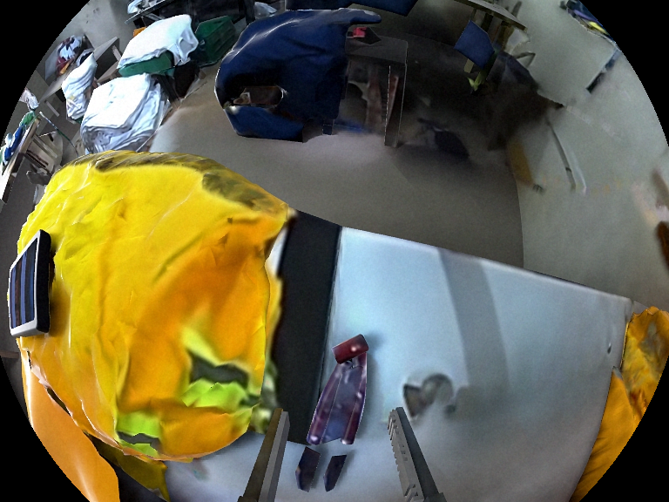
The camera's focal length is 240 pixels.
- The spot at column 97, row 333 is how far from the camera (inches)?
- 3.3 inches.
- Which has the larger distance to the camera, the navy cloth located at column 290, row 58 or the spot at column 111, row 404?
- The navy cloth located at column 290, row 58.
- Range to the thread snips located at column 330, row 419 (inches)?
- 4.8 inches.
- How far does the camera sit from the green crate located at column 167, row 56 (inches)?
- 34.2 inches.
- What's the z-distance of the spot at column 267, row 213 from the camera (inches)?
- 6.0 inches.
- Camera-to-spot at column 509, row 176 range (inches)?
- 41.2 inches.
